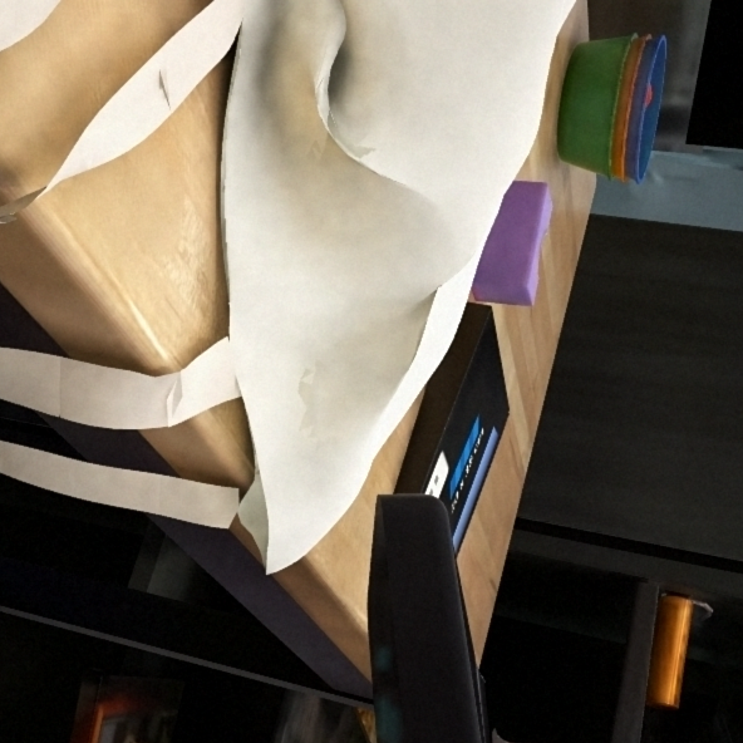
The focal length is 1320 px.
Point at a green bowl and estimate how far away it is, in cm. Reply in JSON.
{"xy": [600, 92], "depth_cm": 105.1}
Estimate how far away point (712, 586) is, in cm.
147.1
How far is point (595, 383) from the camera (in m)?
1.55
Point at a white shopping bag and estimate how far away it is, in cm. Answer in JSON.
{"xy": [339, 175], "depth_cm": 45.2}
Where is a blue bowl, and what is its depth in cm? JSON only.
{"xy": [640, 119], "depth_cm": 103.9}
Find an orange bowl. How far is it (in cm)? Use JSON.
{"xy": [628, 70], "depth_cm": 104.6}
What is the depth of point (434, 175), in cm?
44.3
